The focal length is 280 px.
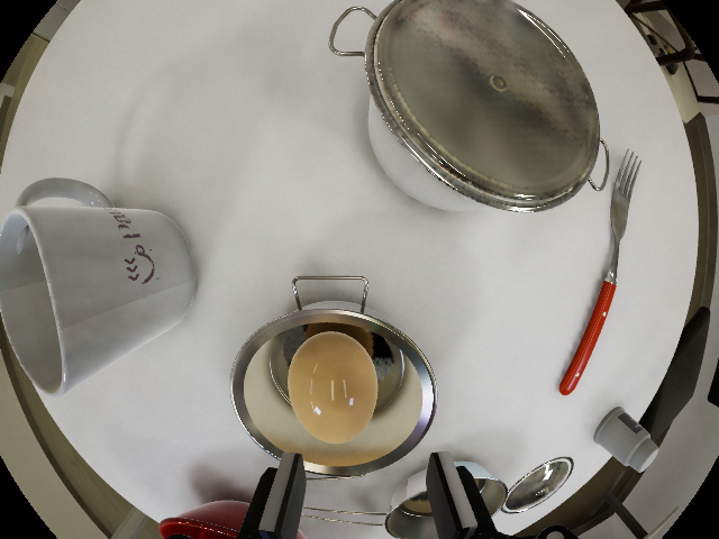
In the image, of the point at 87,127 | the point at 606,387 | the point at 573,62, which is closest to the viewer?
the point at 573,62

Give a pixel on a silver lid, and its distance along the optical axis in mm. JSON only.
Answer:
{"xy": [517, 498], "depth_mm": 178}

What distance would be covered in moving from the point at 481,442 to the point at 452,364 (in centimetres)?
8.2

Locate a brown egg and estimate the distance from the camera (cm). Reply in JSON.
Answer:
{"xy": [325, 398], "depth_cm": 10.8}

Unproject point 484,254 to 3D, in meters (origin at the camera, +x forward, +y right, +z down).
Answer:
(0.148, 0.071, -0.009)

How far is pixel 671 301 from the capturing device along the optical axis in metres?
0.16

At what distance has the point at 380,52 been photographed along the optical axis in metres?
0.07

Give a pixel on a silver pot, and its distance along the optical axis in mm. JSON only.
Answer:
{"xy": [394, 152], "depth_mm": 98}

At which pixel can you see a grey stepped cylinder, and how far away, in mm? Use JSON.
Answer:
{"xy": [621, 436], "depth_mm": 141}

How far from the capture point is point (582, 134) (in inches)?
2.94

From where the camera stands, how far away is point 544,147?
0.257 feet

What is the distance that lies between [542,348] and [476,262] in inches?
3.28

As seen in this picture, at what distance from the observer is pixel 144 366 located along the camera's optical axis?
15.7 cm

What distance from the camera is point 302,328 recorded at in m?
0.15

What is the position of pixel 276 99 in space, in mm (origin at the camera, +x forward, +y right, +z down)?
(134, -47, -97)

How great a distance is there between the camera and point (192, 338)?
15.3 centimetres

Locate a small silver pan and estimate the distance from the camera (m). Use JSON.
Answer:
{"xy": [403, 509], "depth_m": 0.177}

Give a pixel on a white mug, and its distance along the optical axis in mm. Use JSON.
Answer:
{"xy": [128, 262], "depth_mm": 90}

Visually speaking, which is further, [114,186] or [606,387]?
[606,387]

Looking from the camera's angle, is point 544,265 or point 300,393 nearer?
point 300,393

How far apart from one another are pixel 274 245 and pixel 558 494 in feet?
1.30

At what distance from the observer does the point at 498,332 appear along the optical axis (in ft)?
0.51

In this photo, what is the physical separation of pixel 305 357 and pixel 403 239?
78 mm
